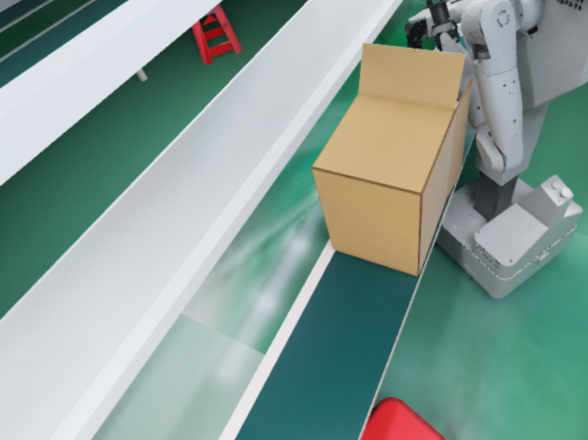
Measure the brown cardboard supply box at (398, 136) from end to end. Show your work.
Real span: about 67.4 cm
Opposite edges: (351, 255), (434, 50)
Span in pixels = sqrt((434 - 351)^2 + (255 - 50)^2) = 221 px
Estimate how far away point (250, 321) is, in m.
1.275
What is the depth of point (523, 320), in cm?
188.3
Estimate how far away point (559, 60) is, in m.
1.145
